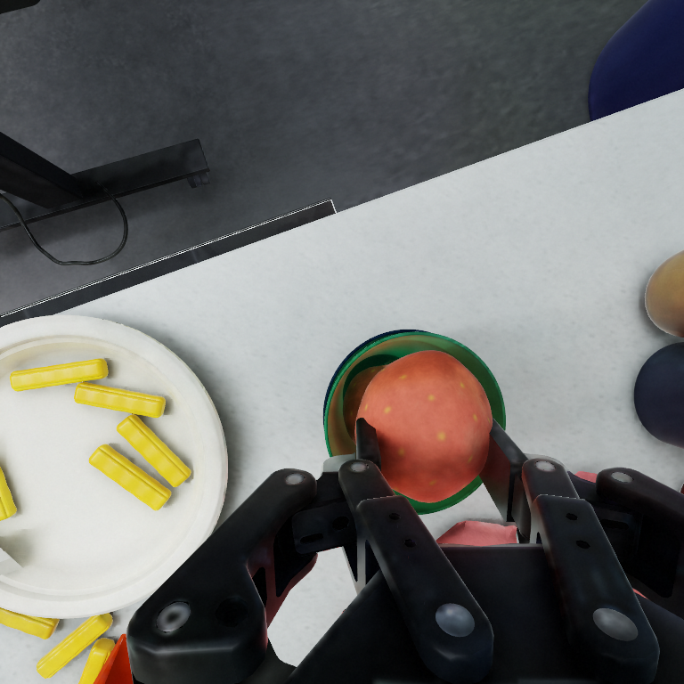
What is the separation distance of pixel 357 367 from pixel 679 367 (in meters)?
0.204

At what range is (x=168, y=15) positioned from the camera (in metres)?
1.071

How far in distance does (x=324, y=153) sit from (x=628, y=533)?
3.802 feet

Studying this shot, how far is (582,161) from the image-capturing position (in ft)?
0.941

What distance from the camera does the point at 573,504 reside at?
9.7cm

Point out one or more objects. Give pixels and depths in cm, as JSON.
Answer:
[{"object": "red toy fruit", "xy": [425, 460], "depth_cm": 14.6}, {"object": "toy fry", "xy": [112, 466], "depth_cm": 25.2}]

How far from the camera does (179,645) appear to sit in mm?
70

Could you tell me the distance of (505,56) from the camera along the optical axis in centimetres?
115.7

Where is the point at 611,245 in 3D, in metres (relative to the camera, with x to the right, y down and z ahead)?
(0.186, -0.067, 0.292)

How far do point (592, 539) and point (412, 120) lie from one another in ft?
4.073

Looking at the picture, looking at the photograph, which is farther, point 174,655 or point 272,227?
point 272,227

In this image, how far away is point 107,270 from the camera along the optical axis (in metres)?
1.086

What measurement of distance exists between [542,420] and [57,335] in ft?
1.020

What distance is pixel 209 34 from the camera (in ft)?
3.552

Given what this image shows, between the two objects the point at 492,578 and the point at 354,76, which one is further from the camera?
the point at 354,76

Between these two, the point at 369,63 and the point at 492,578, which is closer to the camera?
the point at 492,578

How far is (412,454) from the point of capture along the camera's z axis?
0.482 feet

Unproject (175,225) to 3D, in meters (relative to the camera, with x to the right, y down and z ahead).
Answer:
(-0.434, -0.302, 1.097)
